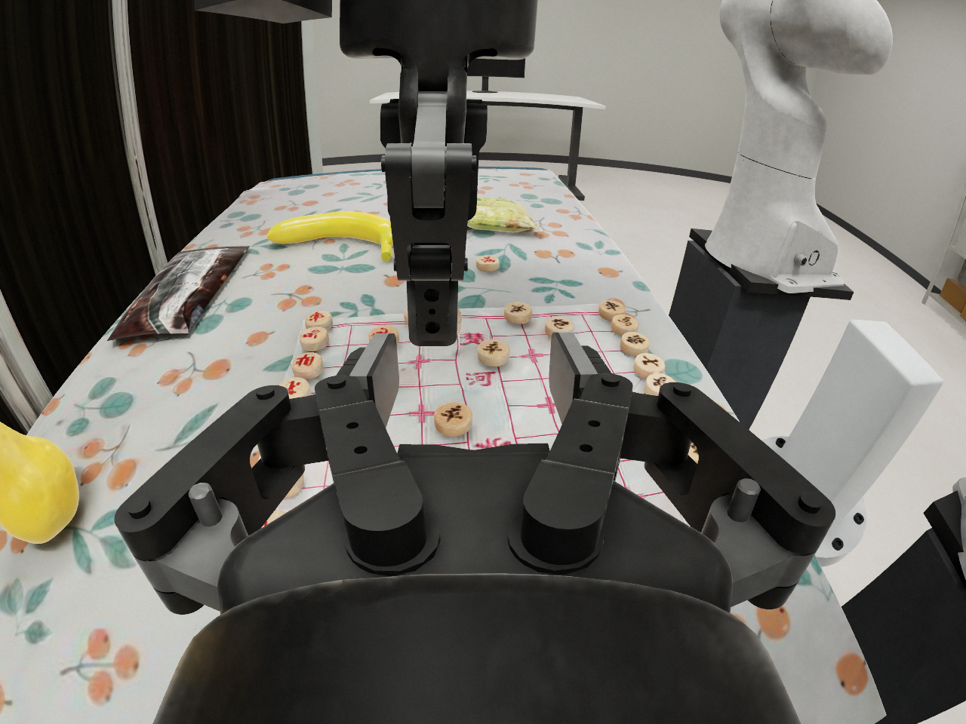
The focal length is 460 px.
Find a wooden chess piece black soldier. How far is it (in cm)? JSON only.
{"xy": [450, 412], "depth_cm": 29.0}
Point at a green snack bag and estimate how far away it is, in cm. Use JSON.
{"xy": [491, 215], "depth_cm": 55.9}
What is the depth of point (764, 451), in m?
0.08
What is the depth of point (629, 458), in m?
0.12
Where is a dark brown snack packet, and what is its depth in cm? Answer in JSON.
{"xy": [161, 301], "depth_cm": 38.9}
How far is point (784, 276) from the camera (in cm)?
48.6
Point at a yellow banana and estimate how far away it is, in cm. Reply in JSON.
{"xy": [284, 234], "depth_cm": 52.5}
